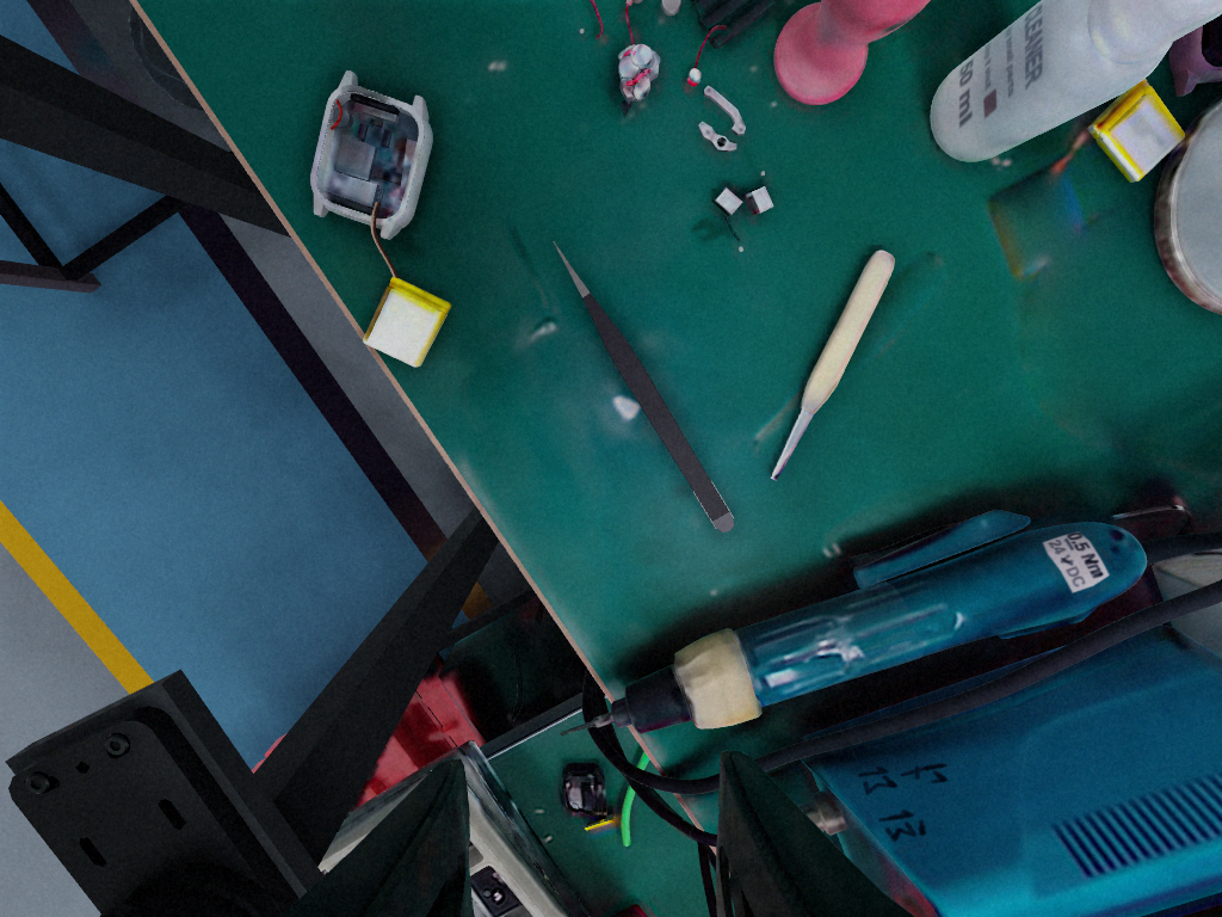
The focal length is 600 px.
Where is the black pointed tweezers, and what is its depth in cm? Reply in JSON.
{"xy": [689, 461], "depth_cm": 24.5}
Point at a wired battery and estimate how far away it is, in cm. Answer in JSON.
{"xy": [394, 332], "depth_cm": 23.4}
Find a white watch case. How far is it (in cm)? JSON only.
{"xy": [349, 182], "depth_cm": 22.1}
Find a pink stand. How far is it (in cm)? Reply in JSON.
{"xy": [826, 62], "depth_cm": 20.5}
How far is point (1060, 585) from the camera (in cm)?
22.2
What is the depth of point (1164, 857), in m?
0.175
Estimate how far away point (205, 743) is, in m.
0.259
